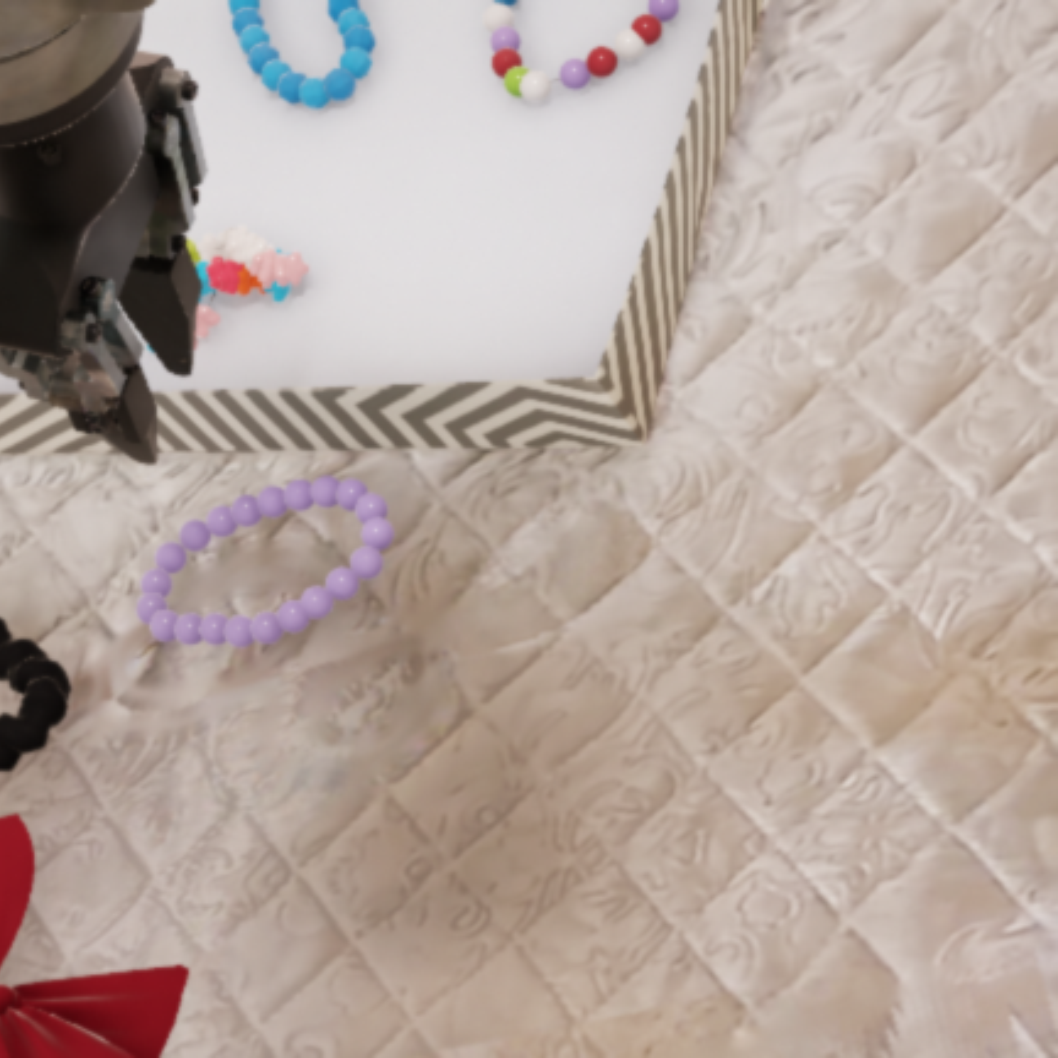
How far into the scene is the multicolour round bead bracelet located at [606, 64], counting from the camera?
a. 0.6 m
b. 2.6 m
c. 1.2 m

c

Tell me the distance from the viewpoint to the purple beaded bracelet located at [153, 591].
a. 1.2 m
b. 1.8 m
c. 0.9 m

a

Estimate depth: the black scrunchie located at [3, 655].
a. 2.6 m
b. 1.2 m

b

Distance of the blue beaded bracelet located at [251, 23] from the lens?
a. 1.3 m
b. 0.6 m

a

